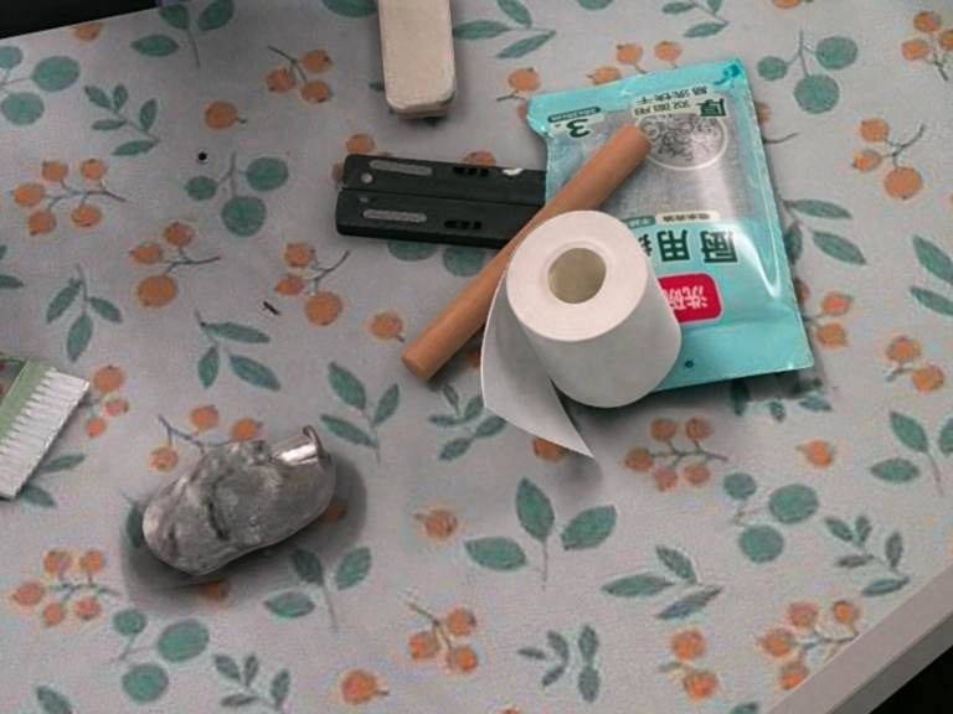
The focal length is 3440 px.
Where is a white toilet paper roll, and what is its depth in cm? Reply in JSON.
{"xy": [606, 331], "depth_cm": 229.3}
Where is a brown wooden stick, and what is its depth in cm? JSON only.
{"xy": [614, 167], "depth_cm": 244.4}
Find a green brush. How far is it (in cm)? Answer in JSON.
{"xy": [31, 428], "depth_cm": 239.7}
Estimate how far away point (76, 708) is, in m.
2.31
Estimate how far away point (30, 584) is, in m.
2.36
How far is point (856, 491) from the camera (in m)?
2.37
